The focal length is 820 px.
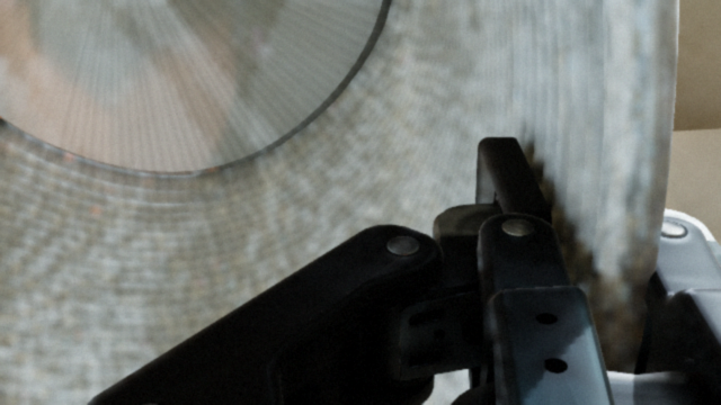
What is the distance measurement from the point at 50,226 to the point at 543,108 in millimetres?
382

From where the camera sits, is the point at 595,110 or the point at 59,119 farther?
the point at 59,119

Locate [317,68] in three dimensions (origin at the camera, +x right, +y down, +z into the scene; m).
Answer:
(-0.025, -0.077, 0.469)

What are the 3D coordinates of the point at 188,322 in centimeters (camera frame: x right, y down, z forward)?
(-8.5, 5.9, 40.5)

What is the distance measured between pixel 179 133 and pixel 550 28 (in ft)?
1.260

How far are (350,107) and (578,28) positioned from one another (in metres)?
0.354

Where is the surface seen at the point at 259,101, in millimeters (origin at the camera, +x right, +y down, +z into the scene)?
(-59, -59, 479)

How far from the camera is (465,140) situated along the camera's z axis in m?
0.266

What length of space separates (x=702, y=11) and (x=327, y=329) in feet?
5.601

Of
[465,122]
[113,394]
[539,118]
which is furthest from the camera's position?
[465,122]

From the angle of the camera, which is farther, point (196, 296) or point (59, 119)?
point (59, 119)

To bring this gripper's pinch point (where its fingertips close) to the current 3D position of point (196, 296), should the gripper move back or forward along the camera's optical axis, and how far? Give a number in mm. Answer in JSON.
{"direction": "forward", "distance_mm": 251}

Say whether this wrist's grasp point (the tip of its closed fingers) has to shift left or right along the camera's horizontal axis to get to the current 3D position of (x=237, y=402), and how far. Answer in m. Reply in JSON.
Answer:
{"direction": "left", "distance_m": 0.050}

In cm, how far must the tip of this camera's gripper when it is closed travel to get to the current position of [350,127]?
29.4

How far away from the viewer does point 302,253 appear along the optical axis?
0.403 meters

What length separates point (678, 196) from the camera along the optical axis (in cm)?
187.8

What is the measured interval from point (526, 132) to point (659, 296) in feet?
0.194

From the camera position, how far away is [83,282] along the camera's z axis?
0.436 metres

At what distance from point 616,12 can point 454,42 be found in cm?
20.8

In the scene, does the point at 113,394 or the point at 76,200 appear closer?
the point at 113,394

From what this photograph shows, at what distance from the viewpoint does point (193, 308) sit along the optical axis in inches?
16.24

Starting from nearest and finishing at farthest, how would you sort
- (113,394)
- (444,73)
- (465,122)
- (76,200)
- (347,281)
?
(113,394) → (347,281) → (465,122) → (444,73) → (76,200)

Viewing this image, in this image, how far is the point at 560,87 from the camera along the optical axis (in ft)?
0.428

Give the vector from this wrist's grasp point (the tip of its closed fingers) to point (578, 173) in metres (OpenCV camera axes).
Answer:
(-0.003, 0.001, -0.044)

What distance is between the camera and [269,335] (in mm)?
100

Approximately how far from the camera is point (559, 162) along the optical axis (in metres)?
0.136

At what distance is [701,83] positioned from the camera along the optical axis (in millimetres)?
1829
